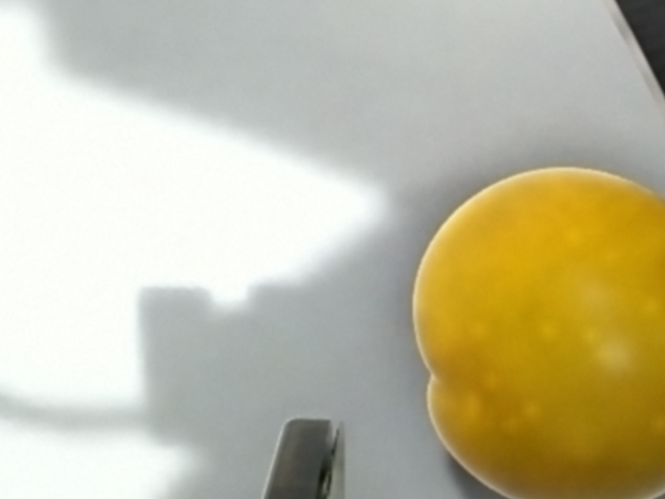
Camera-to-spot at <206, 111> range?
23.1 cm.
Camera-to-spot at <352, 96> range?
22.8 cm.
Camera-to-orange yellow fruit at <597, 385> range?
18.5 cm.
Camera-to-spot at <93, 136> range?
23.5 cm.
Camera-to-spot at <287, 299> range?
24.1 cm.
Camera-to-spot at <622, 297> range?
18.4 cm.
